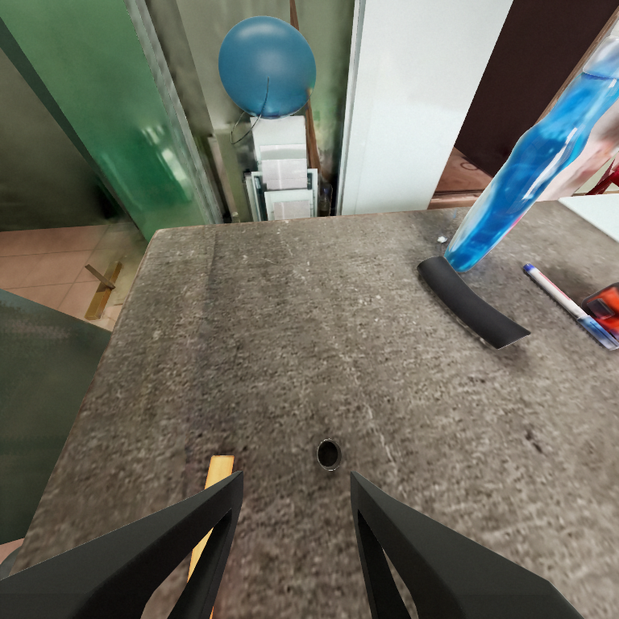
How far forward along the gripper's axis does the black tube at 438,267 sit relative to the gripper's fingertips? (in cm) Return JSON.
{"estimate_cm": 15.6}
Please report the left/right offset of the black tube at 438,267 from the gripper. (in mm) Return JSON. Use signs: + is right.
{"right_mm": 171}
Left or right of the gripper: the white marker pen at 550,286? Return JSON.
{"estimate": "right"}
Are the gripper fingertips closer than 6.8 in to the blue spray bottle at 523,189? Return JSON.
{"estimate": false}
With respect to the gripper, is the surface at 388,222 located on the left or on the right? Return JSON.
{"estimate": "right"}
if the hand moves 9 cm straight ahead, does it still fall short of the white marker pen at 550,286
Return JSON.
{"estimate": true}
